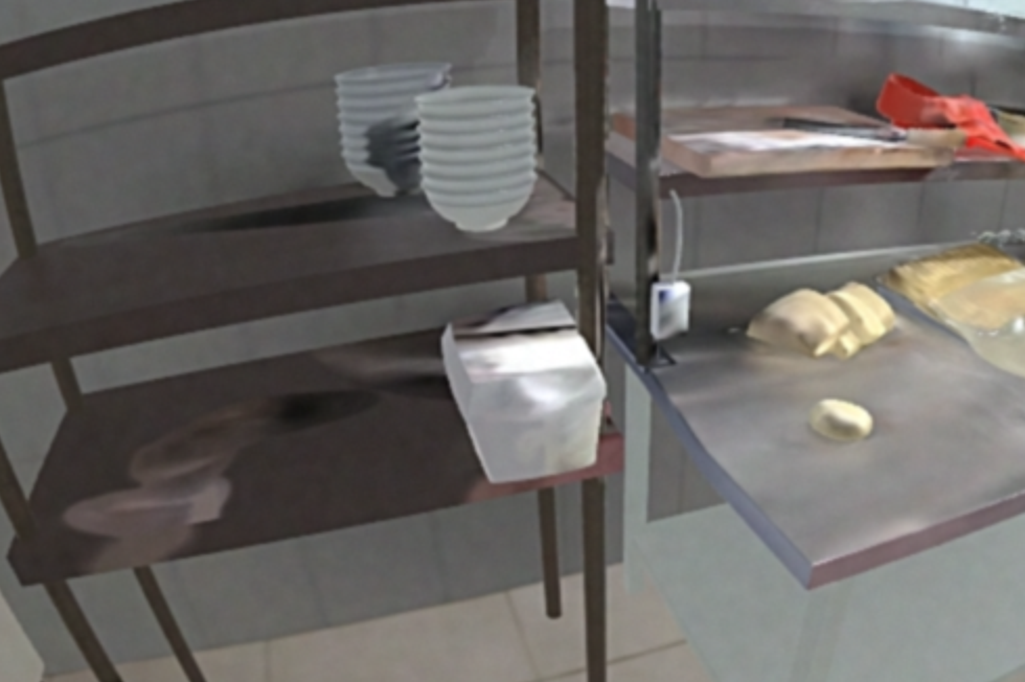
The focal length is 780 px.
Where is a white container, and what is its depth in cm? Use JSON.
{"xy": [557, 396], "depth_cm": 94.9}
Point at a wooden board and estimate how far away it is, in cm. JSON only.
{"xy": [714, 132], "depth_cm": 117.1}
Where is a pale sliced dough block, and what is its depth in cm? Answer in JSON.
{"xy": [971, 293], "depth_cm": 132.6}
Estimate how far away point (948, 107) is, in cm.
125.1
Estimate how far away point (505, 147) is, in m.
0.898
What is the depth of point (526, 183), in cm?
95.3
